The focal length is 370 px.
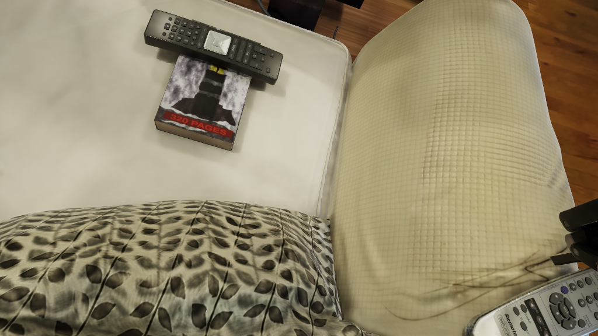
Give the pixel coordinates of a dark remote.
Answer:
(181,29)

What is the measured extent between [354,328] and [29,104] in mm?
478

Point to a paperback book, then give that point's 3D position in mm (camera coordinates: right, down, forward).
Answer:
[185, 108], at (-153, -81, 503)

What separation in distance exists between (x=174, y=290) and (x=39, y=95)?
35.2cm

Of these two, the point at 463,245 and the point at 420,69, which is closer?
the point at 463,245

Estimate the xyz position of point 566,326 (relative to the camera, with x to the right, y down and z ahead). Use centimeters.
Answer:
(22.2, 13.2, 31.1)

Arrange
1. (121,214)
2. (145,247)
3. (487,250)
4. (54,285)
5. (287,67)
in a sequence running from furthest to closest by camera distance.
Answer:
(287,67) → (121,214) → (487,250) → (145,247) → (54,285)

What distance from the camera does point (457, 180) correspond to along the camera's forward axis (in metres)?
0.401

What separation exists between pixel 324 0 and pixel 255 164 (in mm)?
332

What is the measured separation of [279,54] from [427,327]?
0.404 meters

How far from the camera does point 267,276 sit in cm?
33.9

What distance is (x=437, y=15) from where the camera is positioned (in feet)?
1.788

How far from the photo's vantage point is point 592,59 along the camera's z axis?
1.724 meters

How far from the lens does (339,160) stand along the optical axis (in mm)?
574

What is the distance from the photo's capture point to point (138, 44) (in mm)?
548

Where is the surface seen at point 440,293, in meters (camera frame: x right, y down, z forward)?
(0.135, 0.120, 0.355)

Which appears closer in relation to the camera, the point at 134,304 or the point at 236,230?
the point at 134,304

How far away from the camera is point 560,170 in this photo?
1.410ft

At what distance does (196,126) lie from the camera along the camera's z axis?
19.66 inches
